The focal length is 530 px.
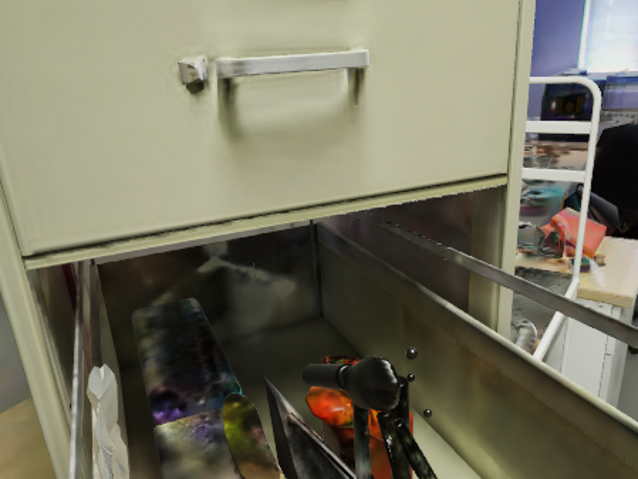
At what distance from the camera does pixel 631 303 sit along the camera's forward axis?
116.5 centimetres

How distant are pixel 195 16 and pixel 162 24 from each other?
0.062 ft

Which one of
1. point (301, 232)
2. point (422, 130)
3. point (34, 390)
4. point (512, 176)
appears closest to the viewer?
point (34, 390)

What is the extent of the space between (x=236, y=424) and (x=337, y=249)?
1.164 ft

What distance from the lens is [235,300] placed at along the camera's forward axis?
768 mm

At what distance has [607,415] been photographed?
1.142 feet

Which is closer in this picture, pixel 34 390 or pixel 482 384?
pixel 34 390

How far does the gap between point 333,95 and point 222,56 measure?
76mm

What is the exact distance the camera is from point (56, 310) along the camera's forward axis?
48.3 centimetres

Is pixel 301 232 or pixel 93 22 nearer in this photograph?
pixel 93 22

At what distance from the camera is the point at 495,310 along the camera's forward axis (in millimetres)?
468

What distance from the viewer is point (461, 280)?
0.527m

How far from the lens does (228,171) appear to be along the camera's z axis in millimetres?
331

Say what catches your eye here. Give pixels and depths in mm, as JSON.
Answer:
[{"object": "black stand", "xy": [371, 377], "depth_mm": 289}]

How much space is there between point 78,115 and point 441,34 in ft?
0.784

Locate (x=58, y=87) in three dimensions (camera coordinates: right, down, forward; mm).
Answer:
(-139, -81, 282)

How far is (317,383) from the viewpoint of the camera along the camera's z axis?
0.362 meters

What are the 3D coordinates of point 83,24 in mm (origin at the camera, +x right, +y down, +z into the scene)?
(-124, -113, 278)
